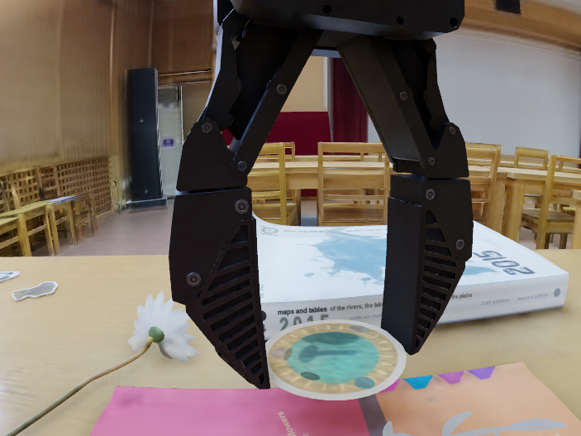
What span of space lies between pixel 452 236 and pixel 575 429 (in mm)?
110

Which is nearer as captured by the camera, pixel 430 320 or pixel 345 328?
pixel 430 320

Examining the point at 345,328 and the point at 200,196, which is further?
the point at 345,328

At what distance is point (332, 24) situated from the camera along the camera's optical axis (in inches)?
4.26

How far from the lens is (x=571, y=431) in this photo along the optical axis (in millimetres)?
119

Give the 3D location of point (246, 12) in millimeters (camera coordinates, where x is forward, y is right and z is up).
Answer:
(104, -14, 61)

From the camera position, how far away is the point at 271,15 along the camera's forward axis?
0.102 metres

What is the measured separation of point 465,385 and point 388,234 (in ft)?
0.299

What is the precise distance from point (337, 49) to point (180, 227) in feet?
0.299

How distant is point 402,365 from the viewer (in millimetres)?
141

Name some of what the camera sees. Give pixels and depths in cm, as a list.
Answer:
- green round sticker (332, 344): 16.1 cm
- white flower (154, 325): 24.1 cm

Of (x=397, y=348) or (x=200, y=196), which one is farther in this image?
(x=397, y=348)

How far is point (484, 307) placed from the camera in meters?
0.265

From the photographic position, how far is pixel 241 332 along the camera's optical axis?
0.127 metres

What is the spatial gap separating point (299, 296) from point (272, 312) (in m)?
0.022

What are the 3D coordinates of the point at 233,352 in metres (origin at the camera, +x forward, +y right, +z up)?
(0.127, -0.021, -0.046)

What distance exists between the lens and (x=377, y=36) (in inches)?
4.74

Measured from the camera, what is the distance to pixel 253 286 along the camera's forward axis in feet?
0.412
